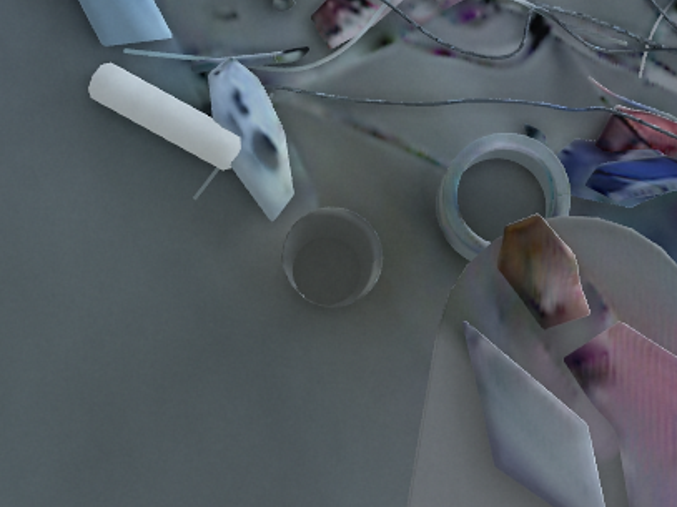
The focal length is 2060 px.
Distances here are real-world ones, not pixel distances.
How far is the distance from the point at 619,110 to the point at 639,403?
28.6 cm

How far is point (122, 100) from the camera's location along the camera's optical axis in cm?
161.4

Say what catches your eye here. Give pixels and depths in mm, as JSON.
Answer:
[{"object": "snack packet", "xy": [336, 12], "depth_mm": 1654}, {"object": "pale spotted slab", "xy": [227, 143], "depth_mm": 1612}, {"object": "pale flat slab", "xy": [521, 416], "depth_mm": 1467}, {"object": "pink slab", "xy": [651, 426], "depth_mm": 1474}]

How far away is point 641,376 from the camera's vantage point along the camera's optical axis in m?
1.478

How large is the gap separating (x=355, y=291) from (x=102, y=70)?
0.263m

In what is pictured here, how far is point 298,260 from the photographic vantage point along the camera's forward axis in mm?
1633

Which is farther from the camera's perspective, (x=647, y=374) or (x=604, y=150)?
(x=604, y=150)

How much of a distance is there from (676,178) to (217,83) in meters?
0.368

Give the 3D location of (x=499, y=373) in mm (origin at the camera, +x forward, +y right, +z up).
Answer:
(1470, 115, -86)

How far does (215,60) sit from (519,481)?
1.408ft

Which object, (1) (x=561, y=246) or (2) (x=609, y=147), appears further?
(2) (x=609, y=147)

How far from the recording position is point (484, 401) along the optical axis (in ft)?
4.815

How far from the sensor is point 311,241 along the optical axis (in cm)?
163.6

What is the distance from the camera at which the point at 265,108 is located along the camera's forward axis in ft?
5.324

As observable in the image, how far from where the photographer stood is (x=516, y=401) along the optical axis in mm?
1468

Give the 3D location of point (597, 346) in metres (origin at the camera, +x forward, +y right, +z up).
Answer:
(1.479, 0.187, -0.067)

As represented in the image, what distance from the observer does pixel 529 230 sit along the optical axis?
1.481 meters
